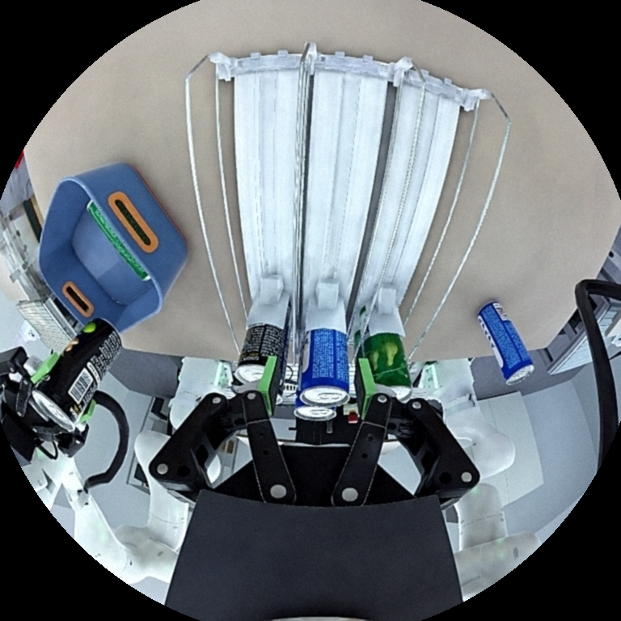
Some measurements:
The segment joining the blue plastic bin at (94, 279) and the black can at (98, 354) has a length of 0.285 metres.
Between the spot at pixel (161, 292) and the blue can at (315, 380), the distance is 0.184 metres.
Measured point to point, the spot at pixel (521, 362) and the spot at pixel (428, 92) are 0.339 metres apart.
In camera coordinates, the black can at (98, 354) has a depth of 0.148 metres.
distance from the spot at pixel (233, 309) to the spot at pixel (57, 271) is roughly 0.364 metres
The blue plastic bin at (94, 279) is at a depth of 0.298 metres.
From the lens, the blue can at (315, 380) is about 0.212 metres away.
